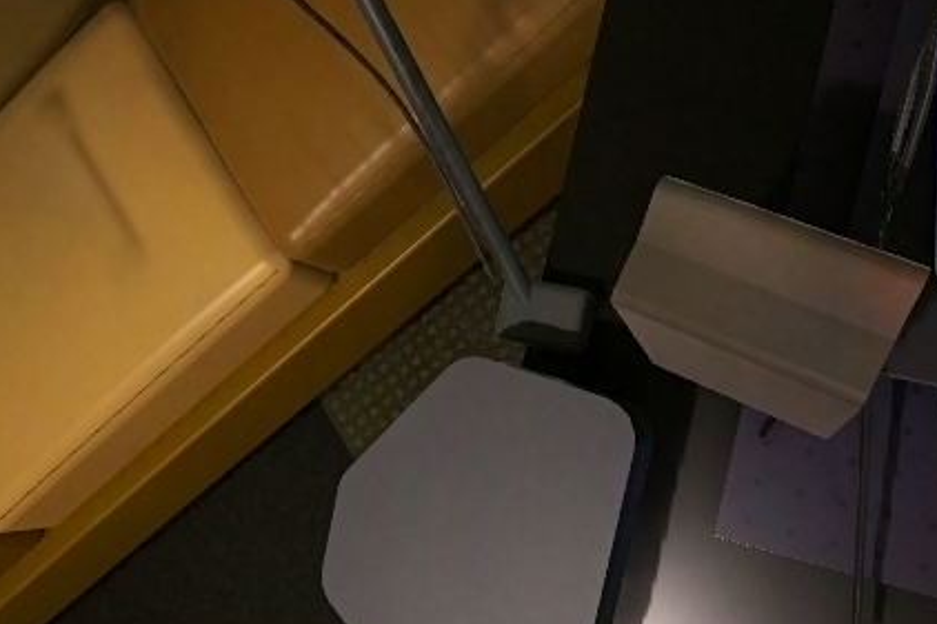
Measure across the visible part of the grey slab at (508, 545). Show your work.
Physical size ≈ 18.4 cm
Opposite edges: (335, 505), (623, 572)
Size in the image = sqrt((623 - 335)^2 + (572 - 505)^2) = 296 px
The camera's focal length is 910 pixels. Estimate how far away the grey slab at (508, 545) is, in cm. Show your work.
Depth = focal length * physical size / size in the image = 910 * 18.4 / 296 = 56.6 cm
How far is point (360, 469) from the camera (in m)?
0.57
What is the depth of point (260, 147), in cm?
108.4
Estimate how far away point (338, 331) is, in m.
1.25
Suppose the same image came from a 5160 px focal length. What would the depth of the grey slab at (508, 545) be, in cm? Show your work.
Depth = focal length * physical size / size in the image = 5160 * 18.4 / 296 = 320.8 cm
